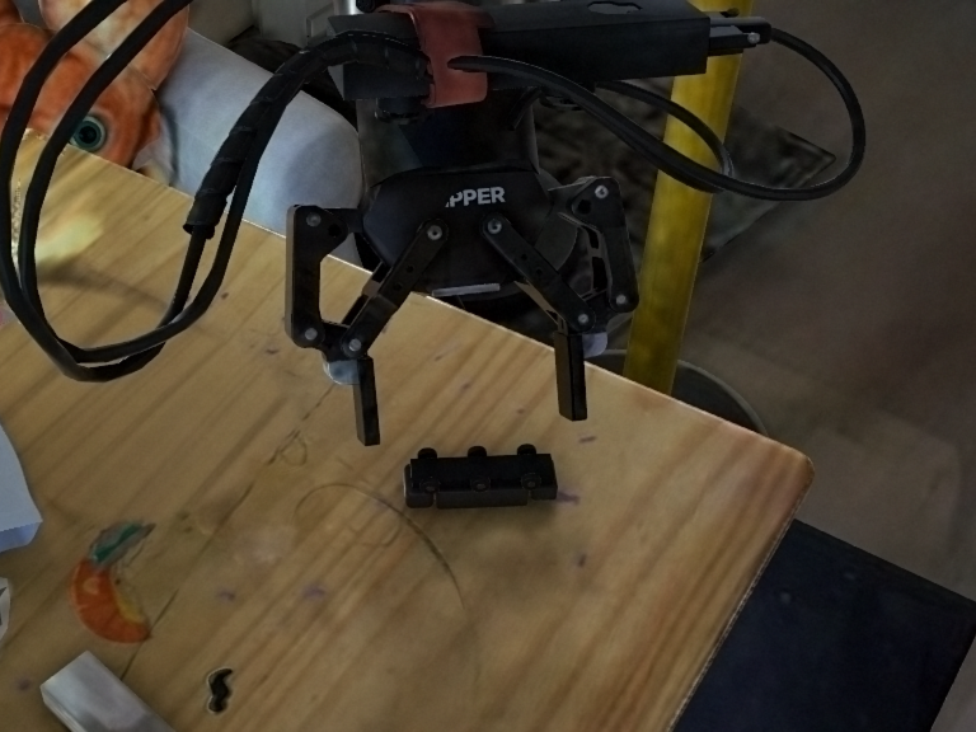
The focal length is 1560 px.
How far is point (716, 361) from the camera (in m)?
2.125
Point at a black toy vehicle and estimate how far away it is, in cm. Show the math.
Position in the image: (511, 487)
Edges: (404, 479), (555, 474)
Apparent size = √((555 − 404)² + (479 − 474)²) = 151 px
Actual size ≈ 6.9 cm
Distance = focal length × actual size ÷ apparent size = 1560 × 6.9 ÷ 151 = 71.3 cm
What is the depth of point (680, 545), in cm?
70.3
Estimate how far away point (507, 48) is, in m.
0.558
